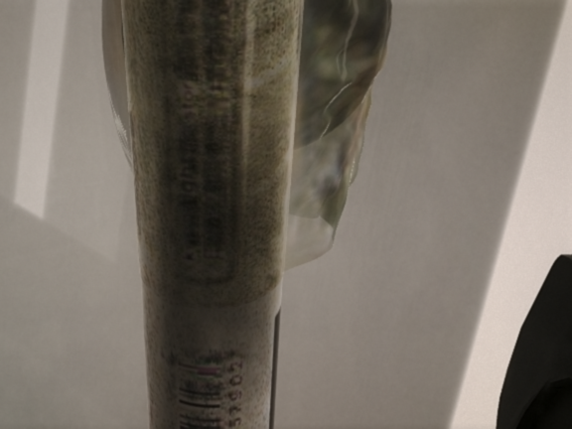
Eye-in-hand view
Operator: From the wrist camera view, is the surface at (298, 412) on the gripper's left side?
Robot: no
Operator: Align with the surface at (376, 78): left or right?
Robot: right
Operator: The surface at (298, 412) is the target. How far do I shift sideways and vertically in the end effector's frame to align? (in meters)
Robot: right by 0.02 m, down by 0.07 m
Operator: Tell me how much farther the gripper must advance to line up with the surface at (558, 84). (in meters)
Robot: 0.11 m
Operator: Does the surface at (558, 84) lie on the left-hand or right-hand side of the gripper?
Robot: right
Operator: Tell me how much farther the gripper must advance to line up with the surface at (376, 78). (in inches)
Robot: 4 in
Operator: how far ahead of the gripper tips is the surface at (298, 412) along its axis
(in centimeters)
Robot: 9 cm
